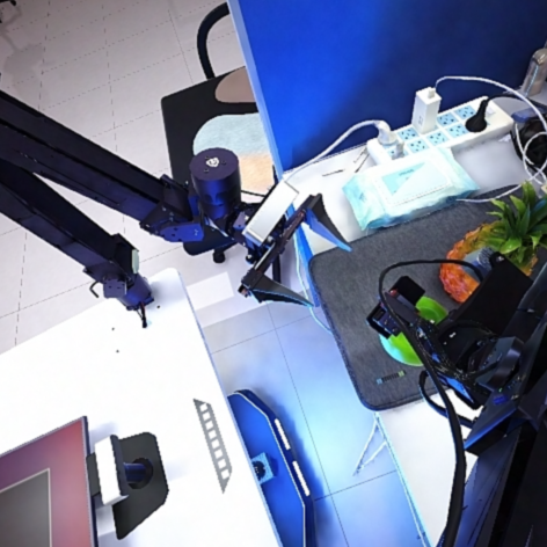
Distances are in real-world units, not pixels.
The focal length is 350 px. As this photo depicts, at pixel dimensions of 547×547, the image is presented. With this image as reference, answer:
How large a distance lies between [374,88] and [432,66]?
0.377ft

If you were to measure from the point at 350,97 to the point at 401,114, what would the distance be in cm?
13.6

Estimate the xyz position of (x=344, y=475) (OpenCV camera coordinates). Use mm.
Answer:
(229, 649, 1106)

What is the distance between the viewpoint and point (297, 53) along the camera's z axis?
1.914ft

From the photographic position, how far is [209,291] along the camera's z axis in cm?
156.4

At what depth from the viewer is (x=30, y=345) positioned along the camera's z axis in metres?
0.700

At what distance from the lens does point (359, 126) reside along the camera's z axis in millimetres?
729

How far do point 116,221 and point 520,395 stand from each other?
204.2 cm

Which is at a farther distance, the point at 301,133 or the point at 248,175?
the point at 248,175

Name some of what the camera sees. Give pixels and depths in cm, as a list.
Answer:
- charger plug [424,104]: 66.0 cm
- white power plug [391,138]: 70.7 cm

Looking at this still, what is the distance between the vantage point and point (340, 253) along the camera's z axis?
0.617 meters

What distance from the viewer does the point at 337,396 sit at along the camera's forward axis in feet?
4.026

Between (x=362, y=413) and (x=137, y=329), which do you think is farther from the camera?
(x=362, y=413)

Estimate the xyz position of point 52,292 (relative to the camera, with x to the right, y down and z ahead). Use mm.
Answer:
(-1111, 97, 1766)

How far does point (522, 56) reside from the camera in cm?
69.6

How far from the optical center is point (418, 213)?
0.634 m

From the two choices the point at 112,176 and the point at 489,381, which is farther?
the point at 112,176

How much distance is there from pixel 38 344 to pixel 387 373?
66.2cm
